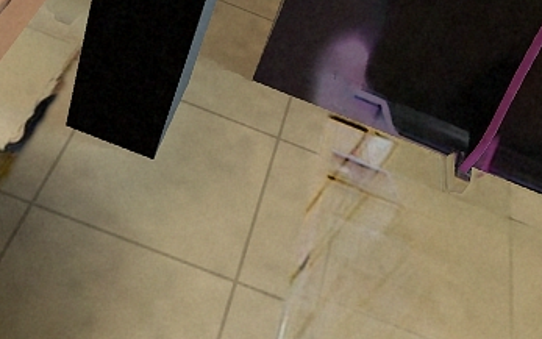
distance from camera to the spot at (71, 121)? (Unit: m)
1.53

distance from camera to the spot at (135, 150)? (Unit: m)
1.55

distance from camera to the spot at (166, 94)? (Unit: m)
1.44

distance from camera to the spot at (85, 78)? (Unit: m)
1.45

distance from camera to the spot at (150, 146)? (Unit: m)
1.53

